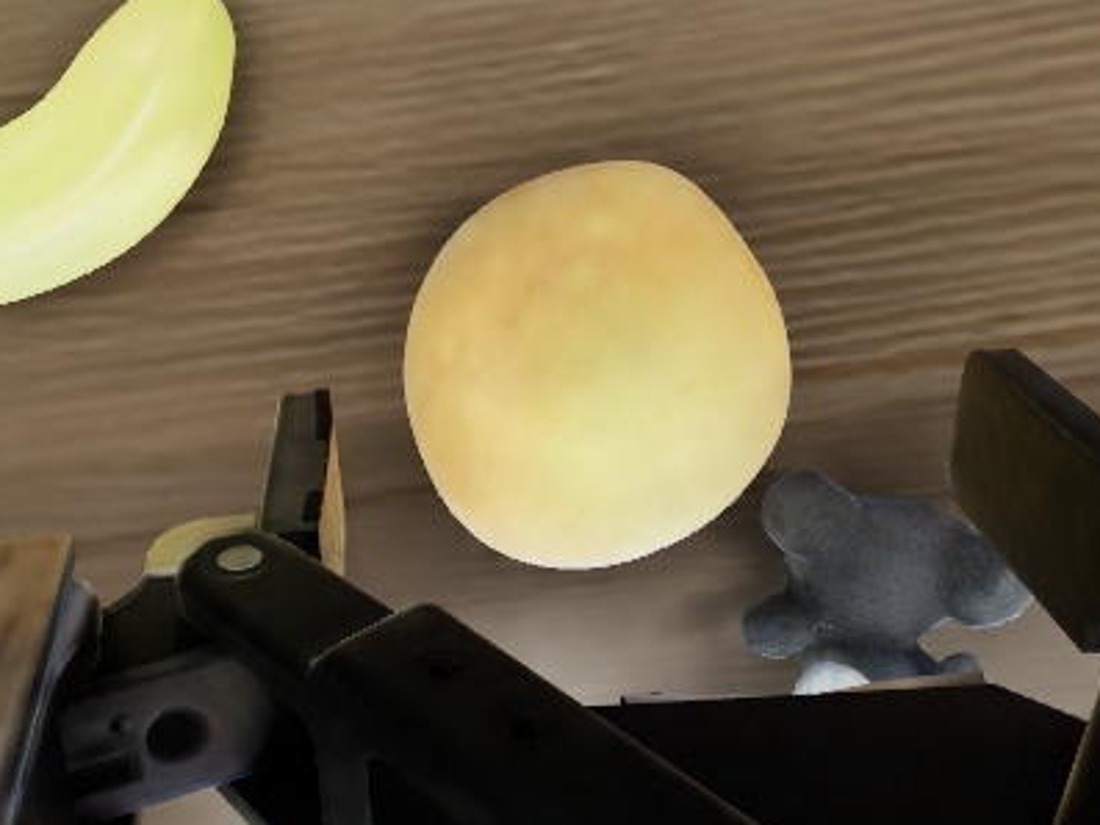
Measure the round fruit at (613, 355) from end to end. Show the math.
Real span ≈ 6.1 cm
Opposite edges: (421, 451), (767, 279)
Span in the image = √((767 - 421)² + (451 - 279)²) = 386 px
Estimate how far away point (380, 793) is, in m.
0.093
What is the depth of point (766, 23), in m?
0.212
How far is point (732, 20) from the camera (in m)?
0.212
